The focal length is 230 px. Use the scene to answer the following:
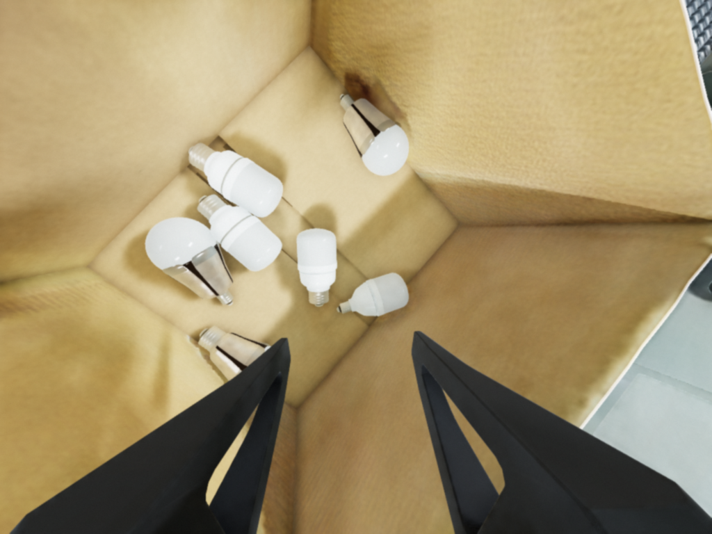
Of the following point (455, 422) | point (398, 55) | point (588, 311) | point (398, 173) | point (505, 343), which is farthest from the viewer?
point (398, 173)

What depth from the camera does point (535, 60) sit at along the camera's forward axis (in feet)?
0.467

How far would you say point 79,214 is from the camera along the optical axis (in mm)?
190

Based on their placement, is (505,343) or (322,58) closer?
(505,343)

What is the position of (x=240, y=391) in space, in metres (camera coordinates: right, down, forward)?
(-0.033, 0.035, 0.066)

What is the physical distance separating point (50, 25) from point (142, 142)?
0.318 ft

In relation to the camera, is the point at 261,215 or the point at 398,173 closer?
the point at 261,215

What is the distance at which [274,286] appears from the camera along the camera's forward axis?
0.302m

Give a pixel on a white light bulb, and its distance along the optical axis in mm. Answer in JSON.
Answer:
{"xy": [312, 251], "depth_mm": 262}

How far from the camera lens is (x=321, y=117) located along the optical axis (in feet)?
0.940

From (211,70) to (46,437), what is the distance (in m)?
0.270

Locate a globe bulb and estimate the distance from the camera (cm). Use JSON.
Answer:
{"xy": [372, 138], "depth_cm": 25.8}

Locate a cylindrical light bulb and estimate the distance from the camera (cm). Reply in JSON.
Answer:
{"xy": [255, 183], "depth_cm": 23.6}

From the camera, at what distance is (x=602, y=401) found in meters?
0.122

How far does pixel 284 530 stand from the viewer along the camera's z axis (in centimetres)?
19.2

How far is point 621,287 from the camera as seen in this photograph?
147 mm

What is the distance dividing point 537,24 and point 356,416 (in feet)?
1.070

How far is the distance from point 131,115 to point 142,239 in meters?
0.153

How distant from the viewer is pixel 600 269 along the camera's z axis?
16.3cm

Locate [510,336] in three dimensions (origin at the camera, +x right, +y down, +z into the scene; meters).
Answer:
(0.120, 0.054, 0.179)
